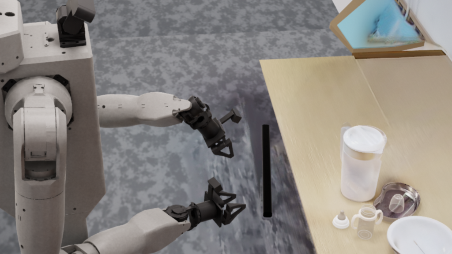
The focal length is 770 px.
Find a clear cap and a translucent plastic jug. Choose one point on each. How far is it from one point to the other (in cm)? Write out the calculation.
Clear cap: at (398, 205), depth ~ 240.1 cm
Translucent plastic jug: at (360, 184), depth ~ 241.6 cm
Offset across the image ~ 13.2 cm
Depth offset = 241.6 - 240.1 = 1.5 cm
Distance = sqrt(offset across the image**2 + depth offset**2) = sqrt(13.2**2 + 1.5**2) = 13.3 cm
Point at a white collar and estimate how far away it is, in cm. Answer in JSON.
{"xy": [345, 222], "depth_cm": 235.0}
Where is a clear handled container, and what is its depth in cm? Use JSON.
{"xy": [363, 229], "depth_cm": 229.0}
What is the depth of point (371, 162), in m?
2.363
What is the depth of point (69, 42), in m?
1.815
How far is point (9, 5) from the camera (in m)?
1.822
